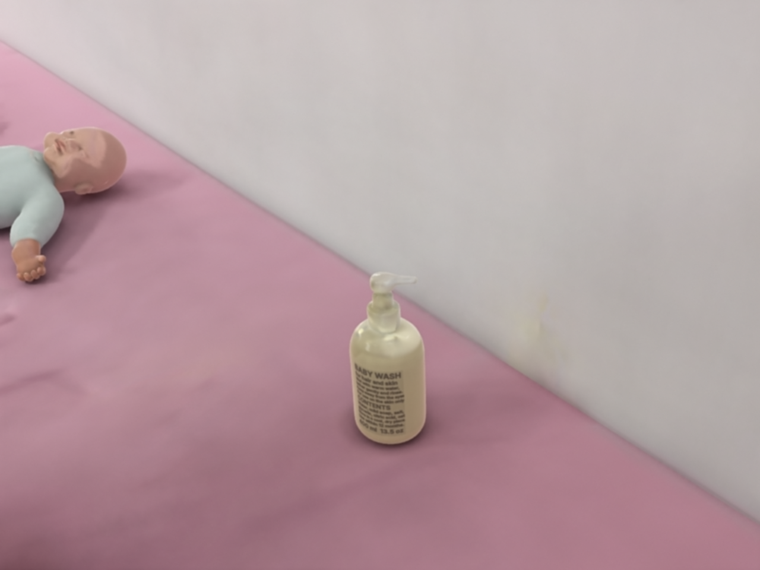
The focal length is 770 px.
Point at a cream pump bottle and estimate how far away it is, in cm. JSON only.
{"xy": [386, 371], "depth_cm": 69.6}
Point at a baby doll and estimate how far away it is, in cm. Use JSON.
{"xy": [32, 206], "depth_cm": 107.6}
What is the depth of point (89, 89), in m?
1.609
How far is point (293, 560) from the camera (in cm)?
63.3
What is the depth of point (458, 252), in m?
0.868
